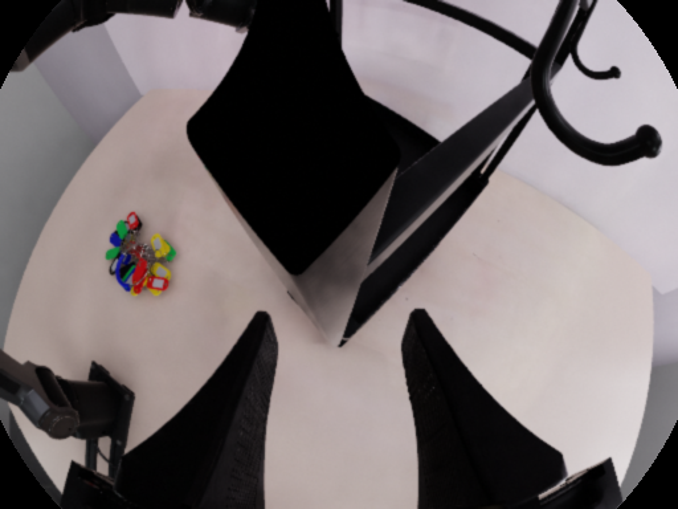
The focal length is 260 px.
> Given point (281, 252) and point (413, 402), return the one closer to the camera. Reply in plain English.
In the depth comparison of point (281, 252) and point (413, 402), the closer one is point (281, 252).
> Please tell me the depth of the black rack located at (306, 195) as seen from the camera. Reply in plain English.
In this image, the depth of the black rack located at (306, 195) is roughly 3.1 centimeters.
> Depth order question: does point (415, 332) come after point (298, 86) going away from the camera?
yes
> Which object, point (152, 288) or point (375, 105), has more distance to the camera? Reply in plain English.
Of point (152, 288) and point (375, 105), the camera is farther from point (152, 288).
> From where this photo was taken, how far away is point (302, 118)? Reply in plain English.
As far as I can tell, point (302, 118) is 2.1 centimeters from the camera.
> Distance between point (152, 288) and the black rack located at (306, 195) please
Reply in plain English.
The segment joining point (152, 288) and the black rack located at (306, 195) has a length of 43.6 centimeters.
